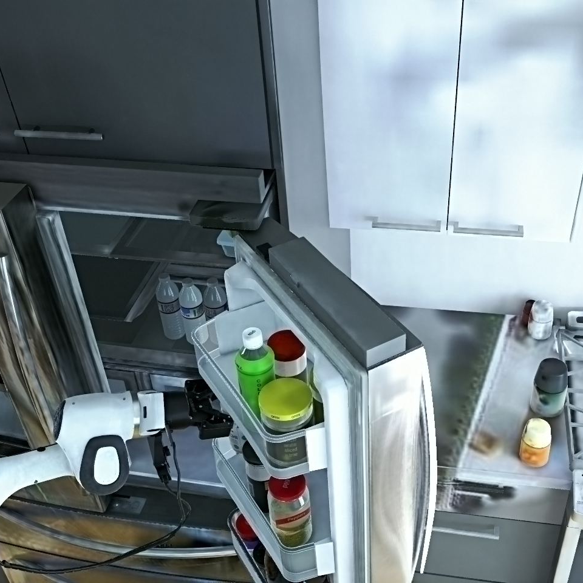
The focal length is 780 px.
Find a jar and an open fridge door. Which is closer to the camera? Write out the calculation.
Jar: pixel (555, 383), depth ≈ 206.2 cm
Open fridge door: pixel (356, 502), depth ≈ 132.7 cm
Depths: 132.7 < 206.2
Closer: open fridge door
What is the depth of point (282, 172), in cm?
145.2
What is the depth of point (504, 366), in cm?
230.2
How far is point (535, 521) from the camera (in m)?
2.119
